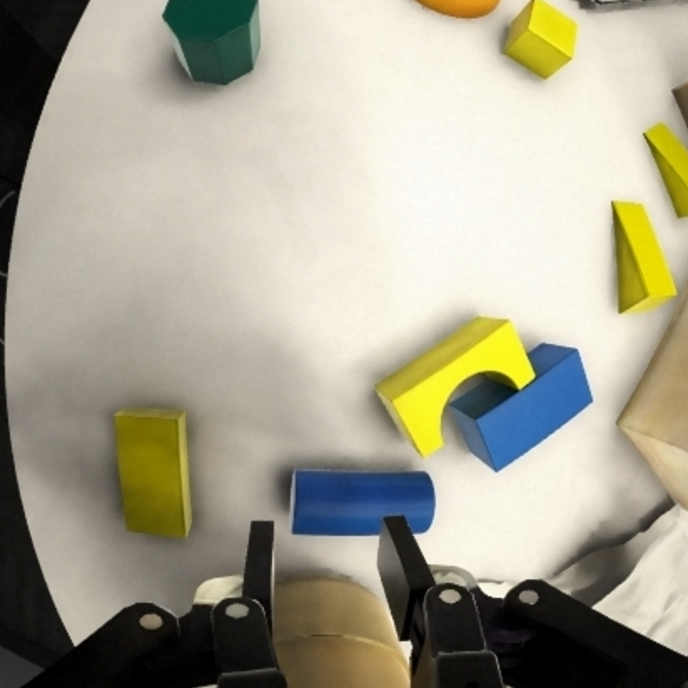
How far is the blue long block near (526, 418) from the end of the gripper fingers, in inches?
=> About 4.0 in.
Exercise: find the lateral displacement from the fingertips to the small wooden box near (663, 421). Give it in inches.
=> Right by 7.4 in.
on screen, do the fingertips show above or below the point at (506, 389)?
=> Below.
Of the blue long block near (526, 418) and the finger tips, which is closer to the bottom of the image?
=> The finger tips.
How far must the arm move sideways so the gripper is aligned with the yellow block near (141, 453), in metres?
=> Left by 0.076 m.
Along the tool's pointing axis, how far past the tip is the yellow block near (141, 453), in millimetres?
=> About 50 mm.
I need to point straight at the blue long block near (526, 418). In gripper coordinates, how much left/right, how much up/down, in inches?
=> Right by 3.6 in / up by 0.9 in.
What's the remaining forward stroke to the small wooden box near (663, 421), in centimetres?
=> About 3.5 cm.
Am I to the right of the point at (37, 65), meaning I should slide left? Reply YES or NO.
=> YES.
